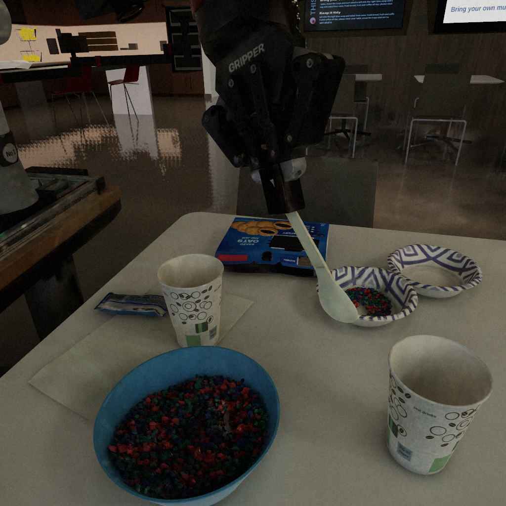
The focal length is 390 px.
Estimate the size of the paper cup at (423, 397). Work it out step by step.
Physical size ~ 13.0 cm
Opposite edges: (389, 451), (459, 343)
Size in the image = sqrt((459 - 389)**2 + (451 - 343)**2) = 129 px
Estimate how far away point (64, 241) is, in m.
0.856
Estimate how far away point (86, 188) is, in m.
0.958
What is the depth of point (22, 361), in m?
0.533
